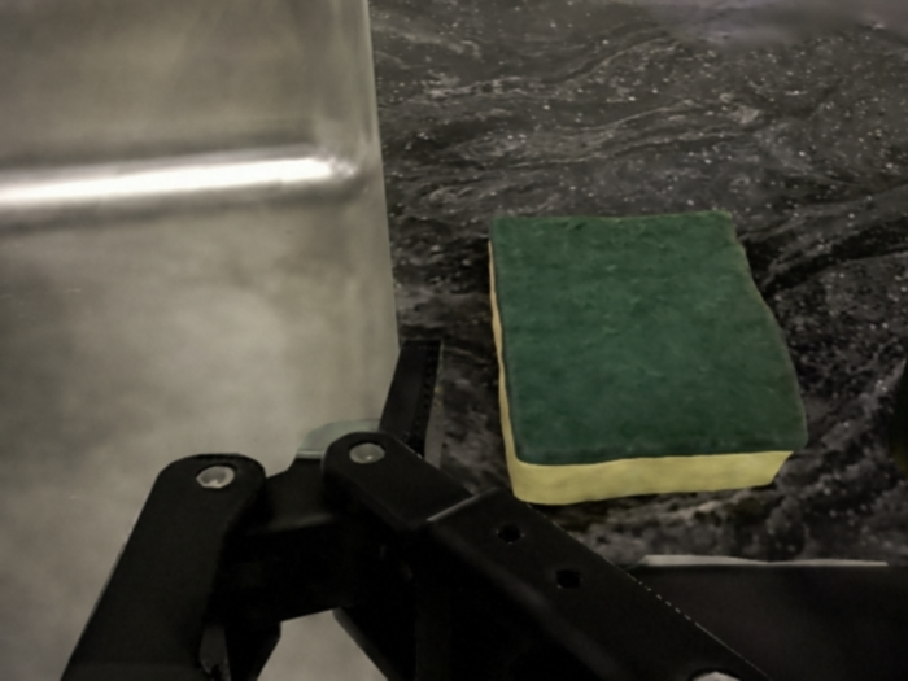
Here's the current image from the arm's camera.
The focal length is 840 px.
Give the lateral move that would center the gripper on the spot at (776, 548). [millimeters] 34 millimetres right.
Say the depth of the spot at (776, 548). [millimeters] 201 millimetres.
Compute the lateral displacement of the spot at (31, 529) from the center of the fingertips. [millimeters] 231 millimetres left.
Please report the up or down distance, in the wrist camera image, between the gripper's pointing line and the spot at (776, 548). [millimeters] 54 millimetres down.
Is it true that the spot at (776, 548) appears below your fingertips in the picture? Yes.
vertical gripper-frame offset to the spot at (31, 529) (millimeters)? 147 millimetres down.
